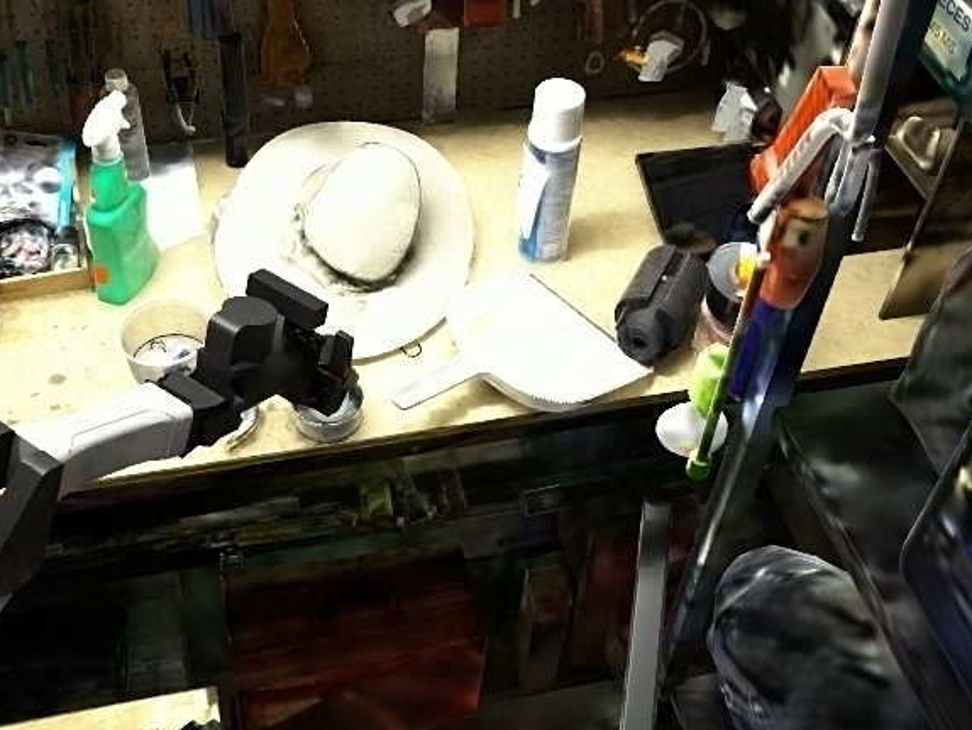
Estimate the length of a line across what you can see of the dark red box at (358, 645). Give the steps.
Physical span ≈ 37.9 cm
Endpoints: (230, 662), (487, 629)
Apparent span = √((487 - 230)² + (662 - 629)²) = 259 px
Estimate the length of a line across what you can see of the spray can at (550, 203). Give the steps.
Physical span ≈ 7.4 cm
Endpoints: (516, 198), (571, 206)
Apparent span = √((571 - 516)² + (206 - 198)²) = 56 px
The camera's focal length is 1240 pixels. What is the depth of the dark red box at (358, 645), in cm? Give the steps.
Depth = focal length · physical span / apparent span = 1240 · 37.9 / 259 = 181.5 cm
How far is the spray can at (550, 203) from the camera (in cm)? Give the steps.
Depth = focal length · physical span / apparent span = 1240 · 7.4 / 56 = 163.9 cm
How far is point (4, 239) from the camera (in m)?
1.64
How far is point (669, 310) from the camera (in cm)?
153.5
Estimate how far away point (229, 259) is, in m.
1.60
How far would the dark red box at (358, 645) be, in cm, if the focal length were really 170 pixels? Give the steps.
Depth = focal length · physical span / apparent span = 170 · 37.9 / 259 = 24.9 cm
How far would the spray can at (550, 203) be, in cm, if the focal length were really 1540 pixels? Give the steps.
Depth = focal length · physical span / apparent span = 1540 · 7.4 / 56 = 203.5 cm
